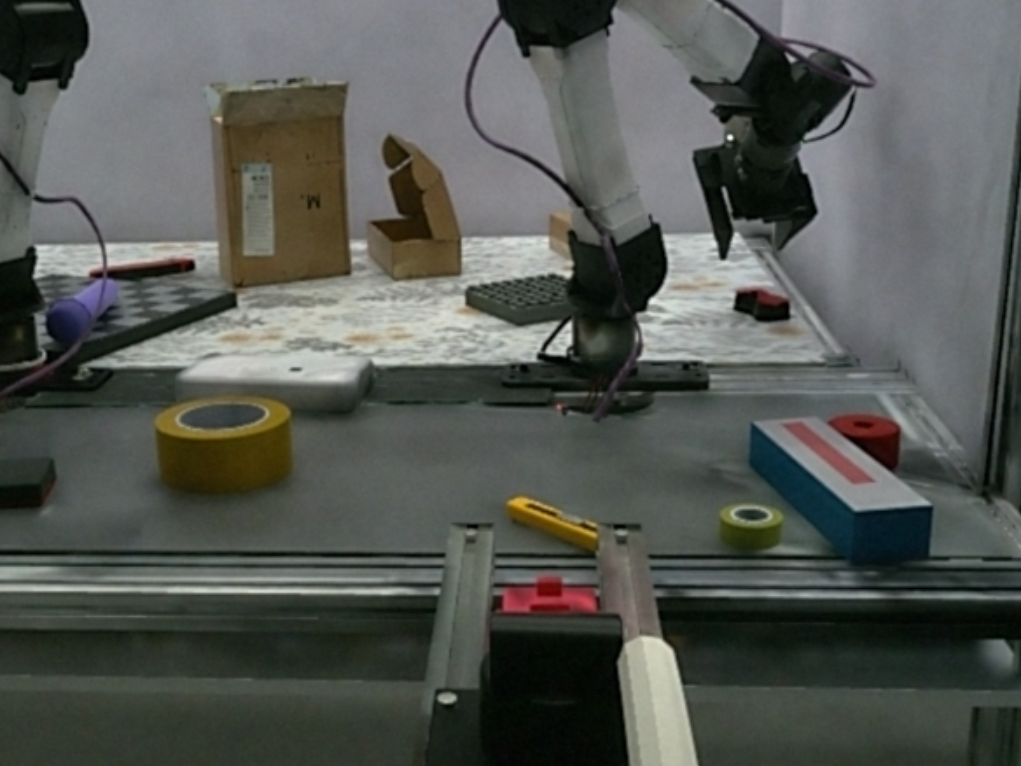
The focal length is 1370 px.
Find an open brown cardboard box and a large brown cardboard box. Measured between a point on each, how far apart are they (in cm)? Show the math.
Open brown cardboard box: pixel (437, 252), depth ≈ 181.3 cm
Large brown cardboard box: pixel (292, 144), depth ≈ 177.4 cm
Gap in the image plane ≈ 23.2 cm
Depth gap = 181.3 - 177.4 = 3.9 cm
Distance = √(gap in the image plane² + depth gap²) = √(23.2² + 3.9²) = 23.5 cm
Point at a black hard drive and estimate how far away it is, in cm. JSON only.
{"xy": [18, 474], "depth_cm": 109.8}
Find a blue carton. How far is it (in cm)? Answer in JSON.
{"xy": [834, 467], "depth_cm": 99.9}
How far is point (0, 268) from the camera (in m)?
1.362
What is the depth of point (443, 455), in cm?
117.0
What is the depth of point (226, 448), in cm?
108.7
